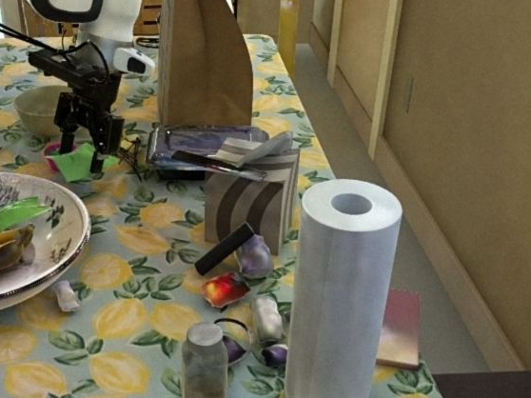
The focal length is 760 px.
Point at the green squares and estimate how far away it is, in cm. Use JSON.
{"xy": [77, 166], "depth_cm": 126.7}
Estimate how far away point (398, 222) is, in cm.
74.4
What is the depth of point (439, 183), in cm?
237.6
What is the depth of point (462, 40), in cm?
216.7
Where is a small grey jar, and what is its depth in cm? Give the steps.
Pixel: (205, 379)
Endpoints: (181, 376), (227, 376)
Span in the image = 227 - 181 = 46 px
Physical span ≈ 5.2 cm
Depth = focal length × physical span / span in the image = 760 × 5.2 / 46 = 85.9 cm
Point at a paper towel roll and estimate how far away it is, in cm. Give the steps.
Pixel: (332, 337)
Endpoints: (292, 295), (384, 312)
Span in the image = √((384 - 292)² + (312 - 295)²) = 94 px
Physical span ≈ 9.8 cm
Depth = focal length × physical span / span in the image = 760 × 9.8 / 94 = 79.2 cm
